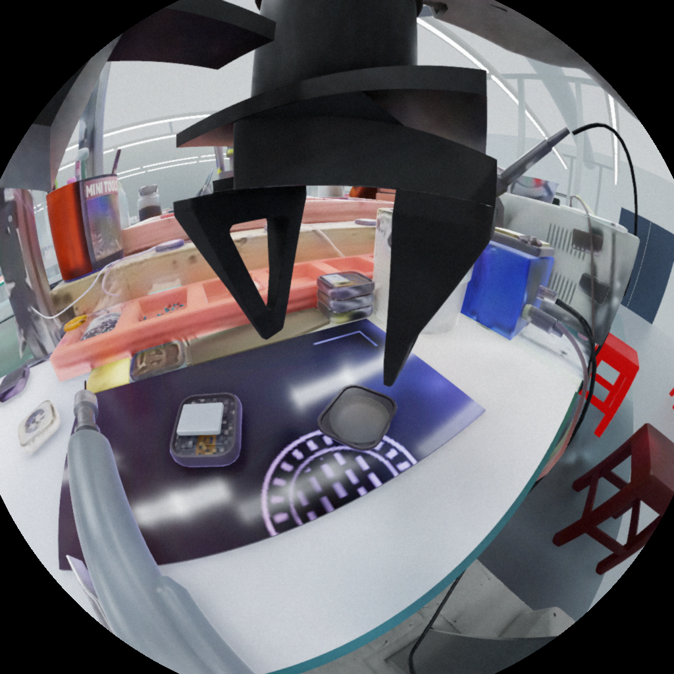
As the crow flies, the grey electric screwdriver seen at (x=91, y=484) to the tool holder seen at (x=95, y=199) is 27.9 centimetres.
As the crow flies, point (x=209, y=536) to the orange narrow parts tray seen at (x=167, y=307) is 23.7 centimetres.
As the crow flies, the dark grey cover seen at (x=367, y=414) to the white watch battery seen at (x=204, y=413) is 8.7 centimetres.
